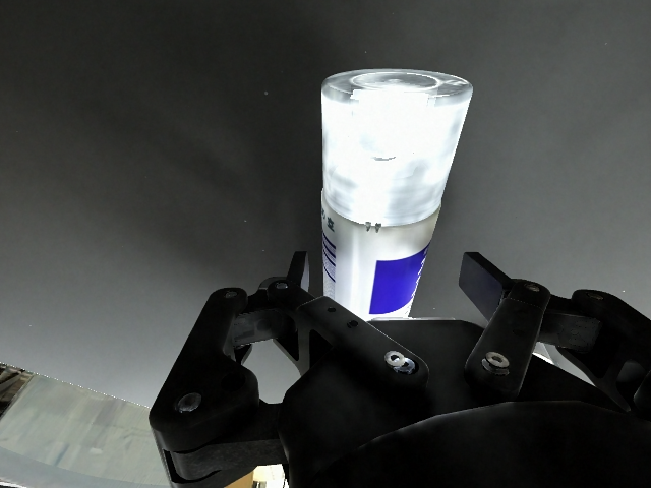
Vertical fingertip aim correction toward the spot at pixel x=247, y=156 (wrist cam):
Up
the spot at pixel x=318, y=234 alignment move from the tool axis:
Left 1.5 in and up 0.1 in
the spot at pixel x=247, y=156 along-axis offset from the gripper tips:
0.6 in
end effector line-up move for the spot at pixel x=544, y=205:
Right 4.3 in and up 1.0 in
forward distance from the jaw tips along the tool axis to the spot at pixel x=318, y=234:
1.3 in
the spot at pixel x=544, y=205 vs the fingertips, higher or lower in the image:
Higher
